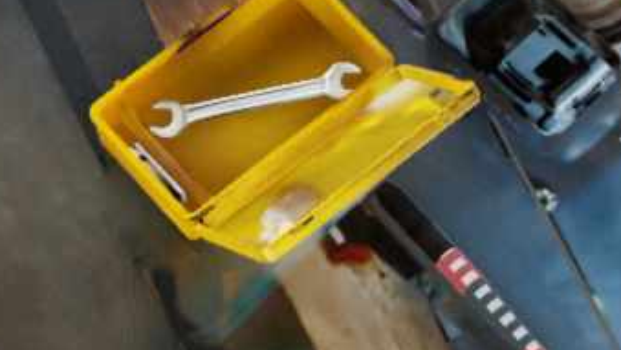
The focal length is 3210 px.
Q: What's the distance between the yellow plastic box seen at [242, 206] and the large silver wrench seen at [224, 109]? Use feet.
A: 0.3 feet.
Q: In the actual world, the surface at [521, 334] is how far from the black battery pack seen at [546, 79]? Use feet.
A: 0.6 feet.
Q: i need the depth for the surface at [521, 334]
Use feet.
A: 6.6 feet.
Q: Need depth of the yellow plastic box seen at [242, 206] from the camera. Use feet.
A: 6.7 feet.
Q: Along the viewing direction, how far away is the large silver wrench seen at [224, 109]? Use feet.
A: 6.9 feet.
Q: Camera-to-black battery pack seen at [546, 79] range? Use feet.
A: 6.8 feet.
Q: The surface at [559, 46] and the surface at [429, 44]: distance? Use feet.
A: 0.3 feet.
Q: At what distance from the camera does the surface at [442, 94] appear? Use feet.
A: 6.6 feet.
